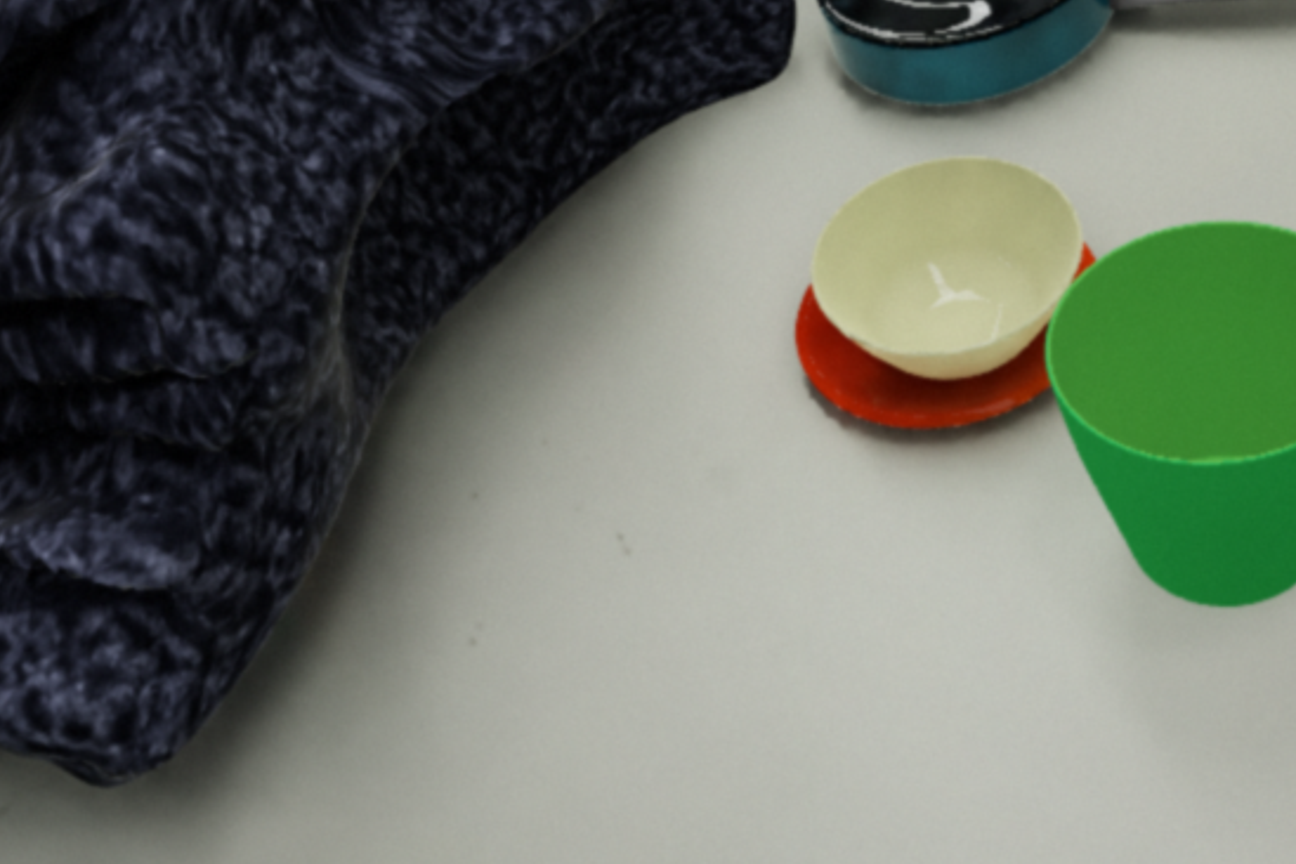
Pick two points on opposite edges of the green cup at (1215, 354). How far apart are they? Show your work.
True size ≈ 9.3 cm
Endpoints: (1143, 570), (1259, 224)
Apparent size = √((1259 − 1143)² + (570 − 224)²) = 365 px
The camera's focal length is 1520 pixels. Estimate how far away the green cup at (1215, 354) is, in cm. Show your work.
Distance from the camera = focal length × true size / apparent size = 1520 × 9.3 / 365 = 38.7 cm
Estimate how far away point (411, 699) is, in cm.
45.8
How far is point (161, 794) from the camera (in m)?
0.462
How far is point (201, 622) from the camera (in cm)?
41.1
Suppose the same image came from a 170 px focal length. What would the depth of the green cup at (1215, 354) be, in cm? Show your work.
Distance from the camera = focal length × true size / apparent size = 170 × 9.3 / 365 = 4.3 cm
